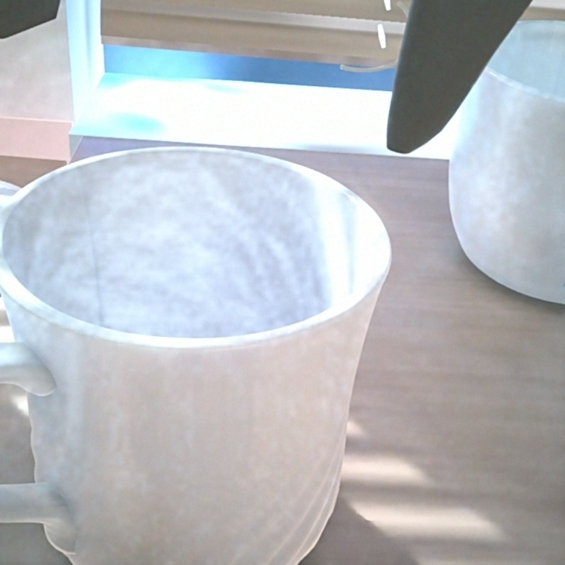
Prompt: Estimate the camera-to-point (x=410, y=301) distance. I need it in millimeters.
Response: ~309 mm

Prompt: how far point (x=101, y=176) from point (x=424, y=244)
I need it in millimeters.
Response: ~185 mm

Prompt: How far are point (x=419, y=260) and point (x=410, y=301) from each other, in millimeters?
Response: ~32 mm

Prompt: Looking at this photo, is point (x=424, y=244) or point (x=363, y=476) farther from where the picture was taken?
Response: point (x=424, y=244)

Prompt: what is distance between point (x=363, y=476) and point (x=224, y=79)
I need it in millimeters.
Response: ~322 mm

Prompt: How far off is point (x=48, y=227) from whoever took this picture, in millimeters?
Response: ~181 mm

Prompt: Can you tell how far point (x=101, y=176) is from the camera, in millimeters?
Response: ~191 mm

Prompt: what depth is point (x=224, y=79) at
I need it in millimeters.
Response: ~495 mm

